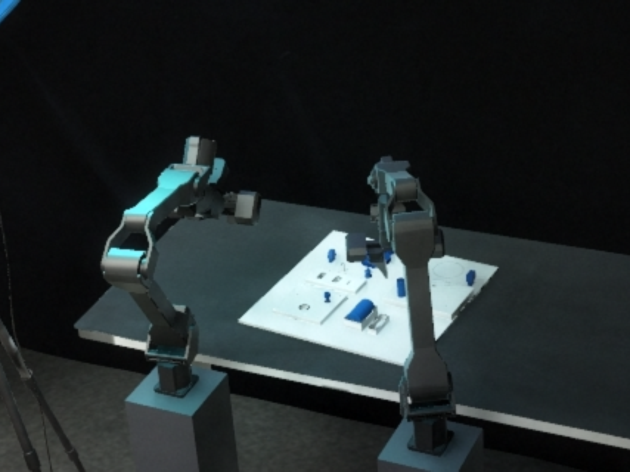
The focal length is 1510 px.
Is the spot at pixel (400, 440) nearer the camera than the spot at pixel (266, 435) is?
Yes
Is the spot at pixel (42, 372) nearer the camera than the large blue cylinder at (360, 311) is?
No
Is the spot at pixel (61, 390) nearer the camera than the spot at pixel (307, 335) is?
No
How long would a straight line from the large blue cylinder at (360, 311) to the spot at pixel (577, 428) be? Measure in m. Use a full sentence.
As the crow flies, the large blue cylinder at (360, 311) to the spot at pixel (577, 428) is 0.50 meters.
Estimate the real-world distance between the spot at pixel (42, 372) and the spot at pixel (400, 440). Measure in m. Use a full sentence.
In the real scene, the spot at pixel (42, 372) and the spot at pixel (400, 440) are separated by 2.03 meters, point to point.
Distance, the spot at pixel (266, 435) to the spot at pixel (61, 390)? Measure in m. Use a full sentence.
The Euclidean distance from the spot at pixel (266, 435) to the spot at pixel (61, 390) measures 0.65 meters.
